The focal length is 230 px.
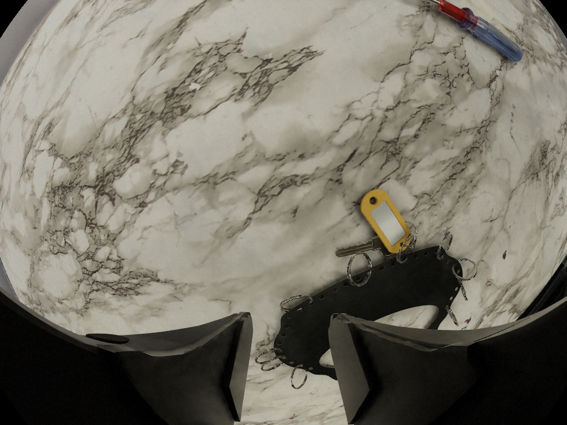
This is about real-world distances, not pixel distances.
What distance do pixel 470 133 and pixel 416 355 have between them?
191 mm

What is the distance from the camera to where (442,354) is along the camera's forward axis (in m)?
0.025

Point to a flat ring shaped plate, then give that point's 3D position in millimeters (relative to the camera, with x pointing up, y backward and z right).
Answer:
(391, 293), at (-62, -154, 83)

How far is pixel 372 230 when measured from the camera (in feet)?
0.496

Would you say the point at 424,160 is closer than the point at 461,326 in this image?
Yes

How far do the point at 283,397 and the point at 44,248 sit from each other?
1.025 feet

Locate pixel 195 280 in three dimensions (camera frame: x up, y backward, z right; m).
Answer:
(-0.051, -0.158, -0.066)

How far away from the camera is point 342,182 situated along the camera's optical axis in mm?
146

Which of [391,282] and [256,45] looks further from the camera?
[391,282]

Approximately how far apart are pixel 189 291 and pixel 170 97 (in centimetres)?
14.5

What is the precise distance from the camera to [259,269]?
6.15 inches

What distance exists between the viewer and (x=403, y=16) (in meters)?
0.121

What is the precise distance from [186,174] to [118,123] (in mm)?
78

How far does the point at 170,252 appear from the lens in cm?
15.5

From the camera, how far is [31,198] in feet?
0.486

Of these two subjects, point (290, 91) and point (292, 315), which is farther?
point (292, 315)

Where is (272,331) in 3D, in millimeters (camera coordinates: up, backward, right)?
(-94, -165, -9)

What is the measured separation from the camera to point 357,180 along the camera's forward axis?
14.6 centimetres
